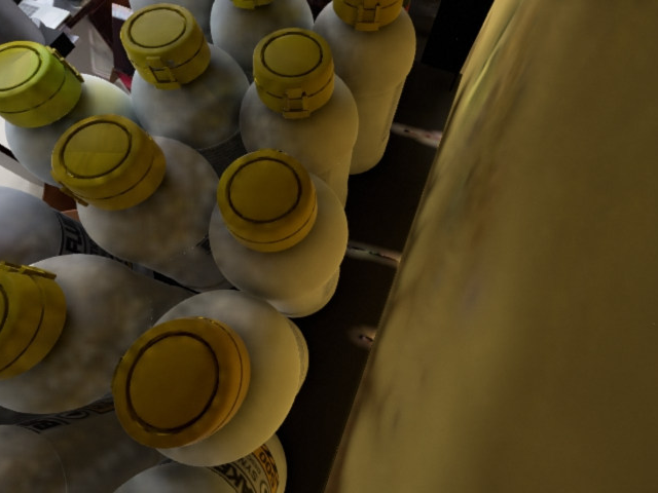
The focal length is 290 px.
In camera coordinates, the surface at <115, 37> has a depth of 77.1 centimetres.
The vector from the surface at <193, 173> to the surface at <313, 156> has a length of 6.7 centimetres.
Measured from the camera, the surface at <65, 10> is 96.5 centimetres away.
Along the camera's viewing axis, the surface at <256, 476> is 15.3 centimetres out.
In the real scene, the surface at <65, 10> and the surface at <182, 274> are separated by 142.2 centimetres, point to point.
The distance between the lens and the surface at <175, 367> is 9.5 centimetres.
